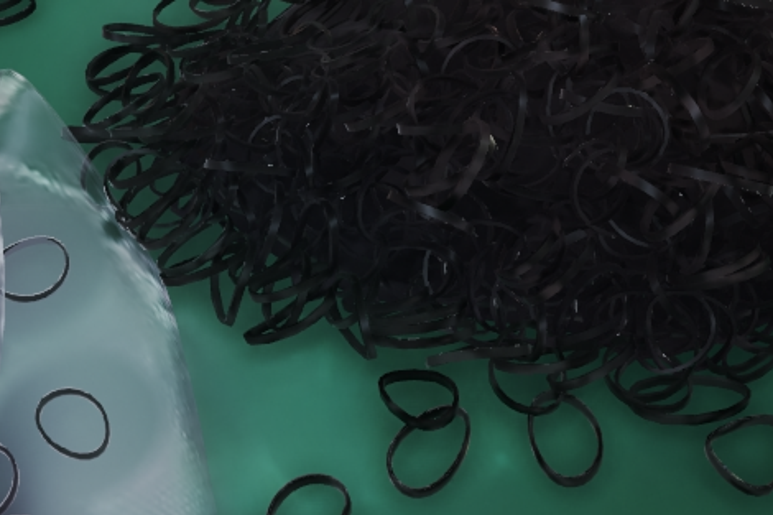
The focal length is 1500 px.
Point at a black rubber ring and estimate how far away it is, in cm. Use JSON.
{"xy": [78, 394], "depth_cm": 49.5}
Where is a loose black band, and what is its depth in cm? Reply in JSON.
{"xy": [461, 413], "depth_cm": 47.6}
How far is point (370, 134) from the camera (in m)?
0.504
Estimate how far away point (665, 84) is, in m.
0.471
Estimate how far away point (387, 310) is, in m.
0.492
